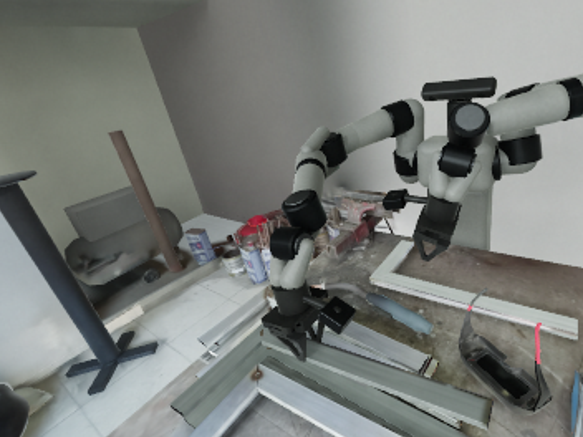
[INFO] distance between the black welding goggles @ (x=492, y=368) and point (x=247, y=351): 43.4 cm.
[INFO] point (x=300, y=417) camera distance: 54.2 cm.
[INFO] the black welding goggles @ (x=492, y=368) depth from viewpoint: 48.6 cm.
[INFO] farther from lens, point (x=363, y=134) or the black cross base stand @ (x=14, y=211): The black cross base stand @ (x=14, y=211).
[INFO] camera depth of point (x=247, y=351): 61.8 cm.
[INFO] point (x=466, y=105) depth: 45.7 cm.
